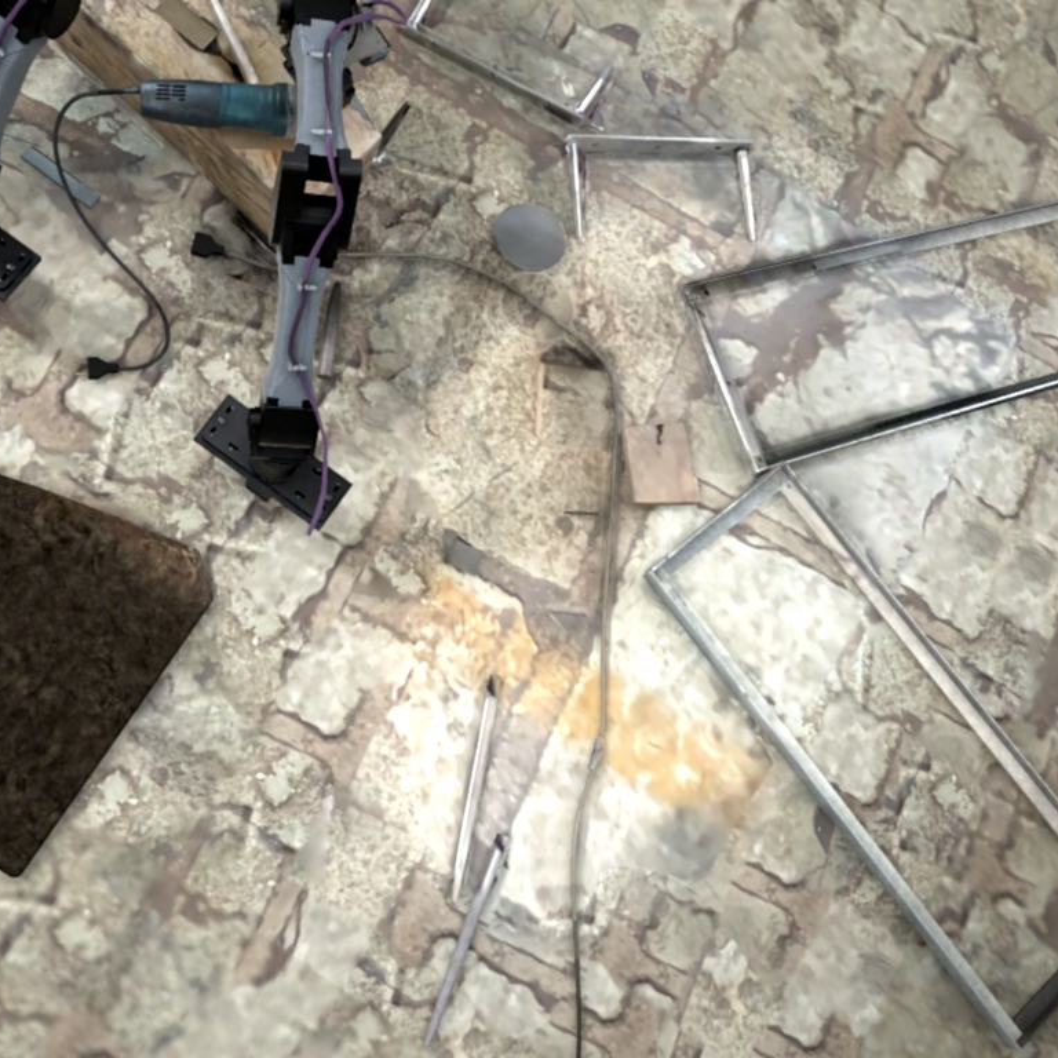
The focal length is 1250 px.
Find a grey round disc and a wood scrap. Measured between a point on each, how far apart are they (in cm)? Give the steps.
Grey round disc: at (525, 227), depth ≈ 201.3 cm
Wood scrap: at (670, 478), depth ≈ 195.6 cm
Gap in the image plane ≈ 46.1 cm
Depth gap = 201.3 - 195.6 = 5.7 cm
Distance = √(gap in the image plane² + depth gap²) = √(46.1² + 5.7²) = 46.5 cm
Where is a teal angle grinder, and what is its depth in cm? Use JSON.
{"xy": [265, 115], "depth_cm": 173.9}
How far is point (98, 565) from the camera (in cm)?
172.5
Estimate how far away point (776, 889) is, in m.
1.866
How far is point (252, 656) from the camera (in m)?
1.765
